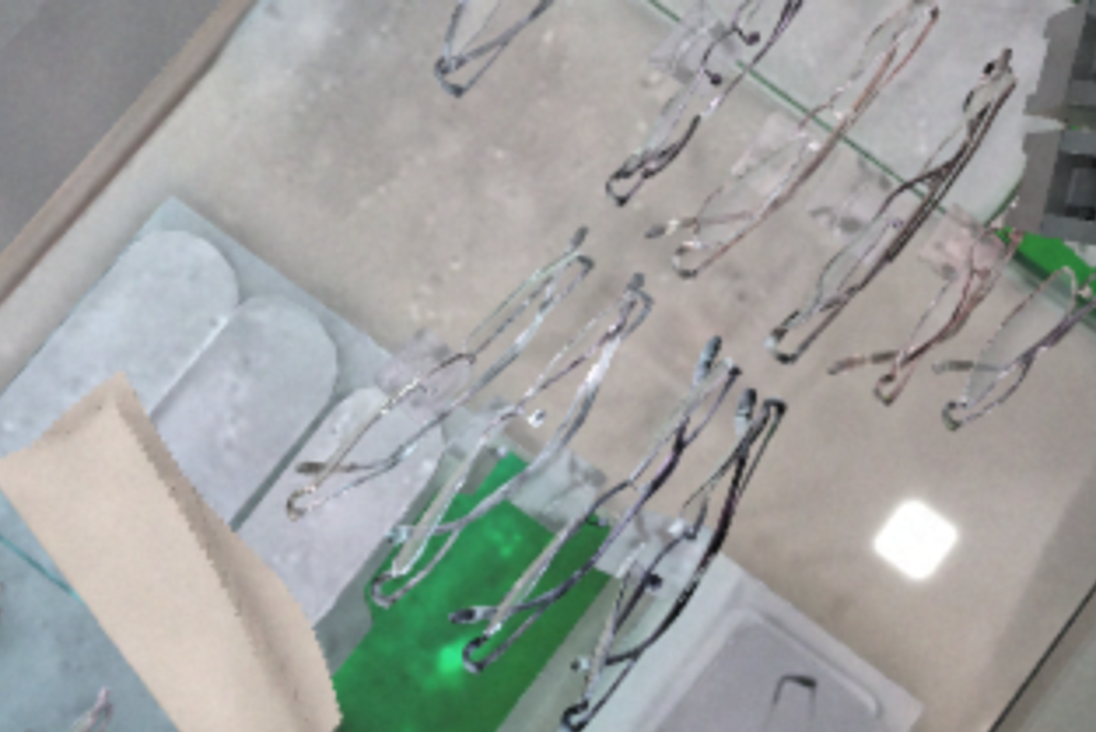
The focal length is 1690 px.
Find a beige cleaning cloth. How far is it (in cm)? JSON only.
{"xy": [82, 516], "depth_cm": 56.1}
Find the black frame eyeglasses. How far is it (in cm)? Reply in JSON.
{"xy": [656, 555], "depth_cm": 57.3}
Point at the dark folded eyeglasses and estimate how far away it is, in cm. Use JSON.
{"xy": [866, 194], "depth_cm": 59.8}
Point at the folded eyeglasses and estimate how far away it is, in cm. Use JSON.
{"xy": [1010, 348], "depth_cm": 57.3}
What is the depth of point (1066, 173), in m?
0.425
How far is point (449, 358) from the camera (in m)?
0.567
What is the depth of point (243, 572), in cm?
57.0
